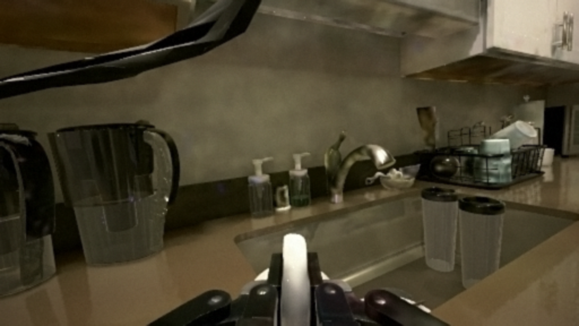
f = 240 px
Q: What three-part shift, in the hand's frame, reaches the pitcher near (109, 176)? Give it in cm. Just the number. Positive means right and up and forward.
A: -32.9, 2.6, 28.7
